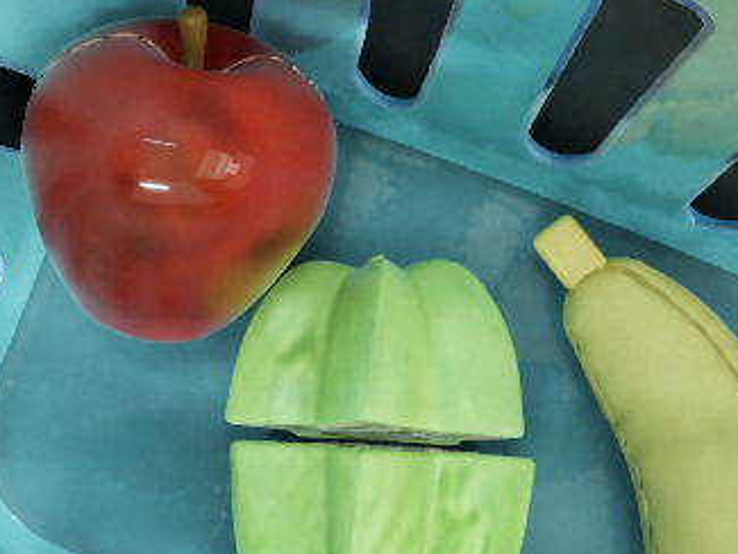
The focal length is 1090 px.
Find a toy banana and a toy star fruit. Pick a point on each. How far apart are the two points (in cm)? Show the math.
Toy banana: pixel (718, 439), depth ≈ 18.0 cm
Toy star fruit: pixel (314, 328), depth ≈ 18.6 cm
Difference across the image ≈ 6.9 cm
Depth difference = 18.6 − 18.0 = 0.6 cm
Distance = √(difference across the image² + depth difference²) = √(6.9² + 0.6²) = 6.9 cm
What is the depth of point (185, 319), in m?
0.179
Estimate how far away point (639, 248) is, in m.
0.211
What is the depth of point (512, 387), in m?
0.182
